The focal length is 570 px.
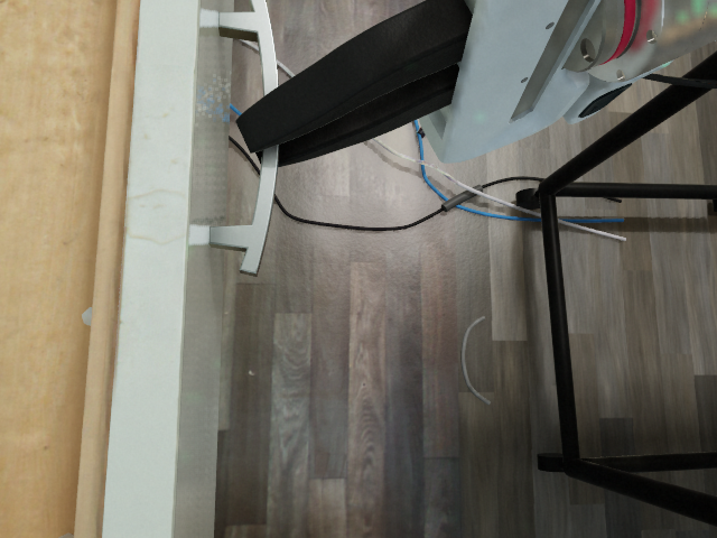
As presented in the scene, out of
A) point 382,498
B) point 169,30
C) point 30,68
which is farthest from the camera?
point 382,498

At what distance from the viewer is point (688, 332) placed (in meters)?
1.111

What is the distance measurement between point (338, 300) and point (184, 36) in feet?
2.773

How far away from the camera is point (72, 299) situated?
10.26 inches

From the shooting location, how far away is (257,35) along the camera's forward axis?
0.849 feet

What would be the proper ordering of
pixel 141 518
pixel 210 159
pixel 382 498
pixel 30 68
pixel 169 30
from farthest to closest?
pixel 382 498 → pixel 30 68 → pixel 210 159 → pixel 169 30 → pixel 141 518

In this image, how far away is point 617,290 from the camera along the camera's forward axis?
3.630 feet

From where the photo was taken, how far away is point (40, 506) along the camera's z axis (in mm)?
243

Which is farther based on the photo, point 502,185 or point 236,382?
point 502,185

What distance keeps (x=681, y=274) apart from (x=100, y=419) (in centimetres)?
119.6

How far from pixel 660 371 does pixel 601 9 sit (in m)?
1.023

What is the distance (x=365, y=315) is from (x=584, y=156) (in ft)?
1.472

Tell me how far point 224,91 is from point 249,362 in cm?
75.1

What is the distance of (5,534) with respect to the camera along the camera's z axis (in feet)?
0.786

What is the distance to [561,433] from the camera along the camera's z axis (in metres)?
0.945

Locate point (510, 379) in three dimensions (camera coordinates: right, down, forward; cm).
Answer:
(27.8, 20.2, 104.4)

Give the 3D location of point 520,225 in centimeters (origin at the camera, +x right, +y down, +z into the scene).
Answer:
(31.4, -8.4, 110.4)

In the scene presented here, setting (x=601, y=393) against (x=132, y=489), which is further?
(x=601, y=393)

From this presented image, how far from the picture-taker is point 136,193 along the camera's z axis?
0.182m

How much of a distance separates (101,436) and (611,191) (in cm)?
102.4

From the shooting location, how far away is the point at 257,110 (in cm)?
24.0

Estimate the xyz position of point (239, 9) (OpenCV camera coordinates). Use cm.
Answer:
(-23.2, -50.5, 110.8)

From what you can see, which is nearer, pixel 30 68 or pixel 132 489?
pixel 132 489
